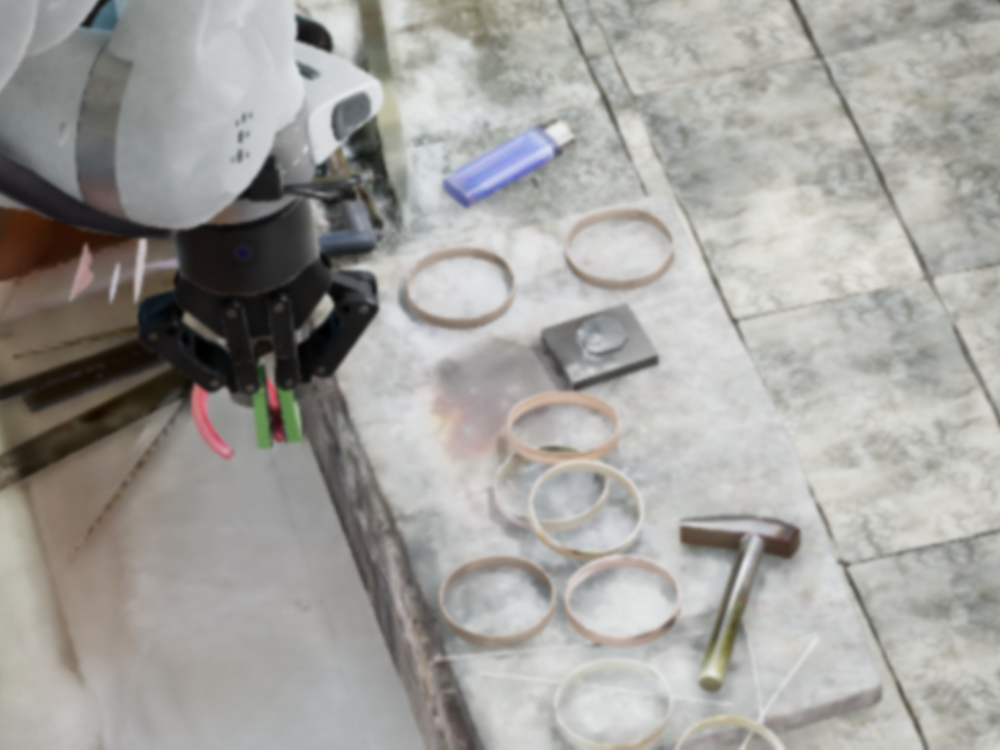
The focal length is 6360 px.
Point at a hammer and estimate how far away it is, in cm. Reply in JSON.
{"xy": [760, 539], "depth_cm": 336.1}
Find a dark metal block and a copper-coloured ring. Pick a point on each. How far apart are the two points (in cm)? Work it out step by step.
Dark metal block: pixel (593, 341), depth ≈ 348.0 cm
Copper-coloured ring: pixel (538, 398), depth ≈ 345.7 cm
Difference in the image plane ≈ 4.3 cm
Depth difference = 348.0 − 345.7 = 2.3 cm
Straight-line distance = √(difference in the image plane² + depth difference²) = √(4.3² + 2.3²) = 4.9 cm
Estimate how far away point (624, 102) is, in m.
3.668
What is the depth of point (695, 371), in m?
3.478
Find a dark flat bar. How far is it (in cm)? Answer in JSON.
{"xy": [133, 367], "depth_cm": 379.5}
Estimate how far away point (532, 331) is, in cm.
350.8
